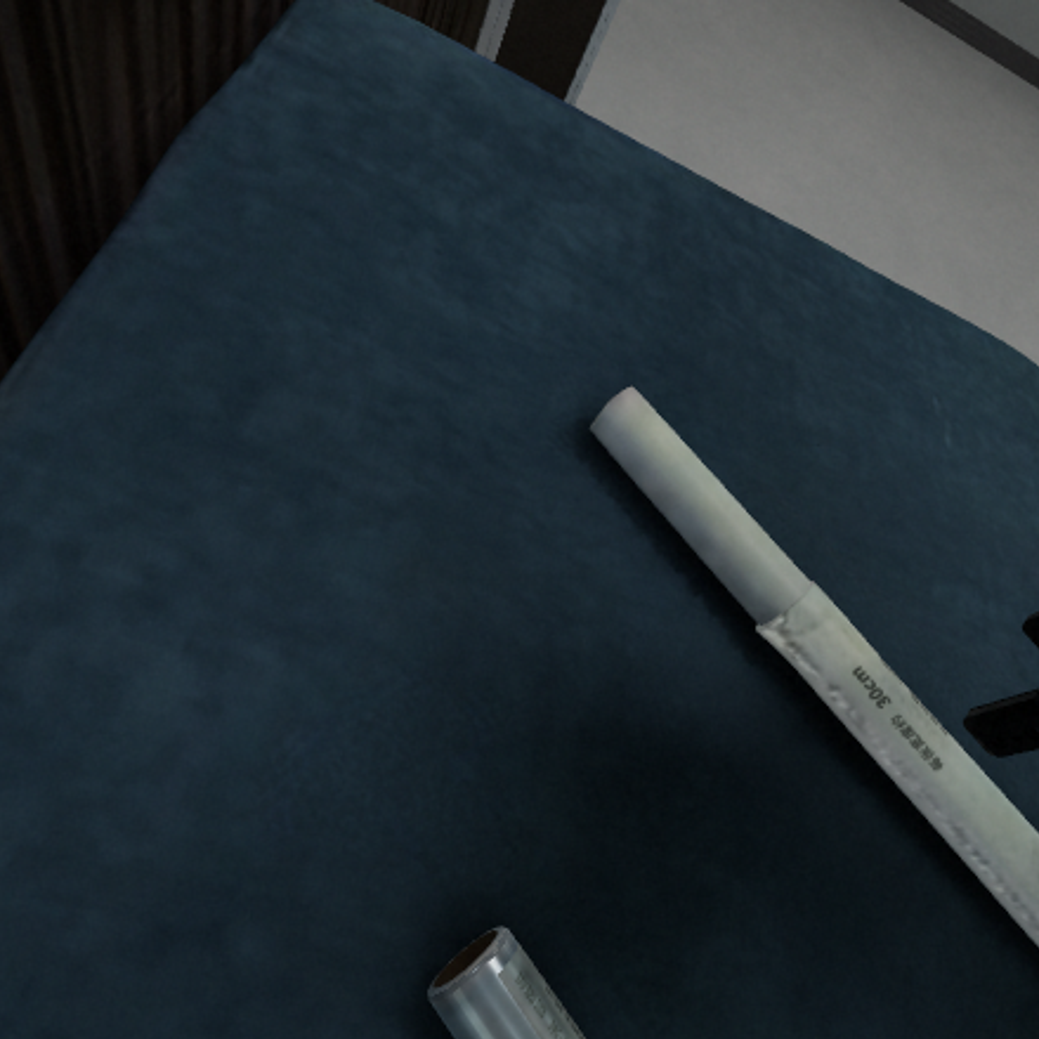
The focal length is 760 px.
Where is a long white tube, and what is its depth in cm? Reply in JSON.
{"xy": [988, 815], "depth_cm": 40.4}
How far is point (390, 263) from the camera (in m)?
0.457
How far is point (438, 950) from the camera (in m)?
0.311
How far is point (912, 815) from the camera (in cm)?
43.1
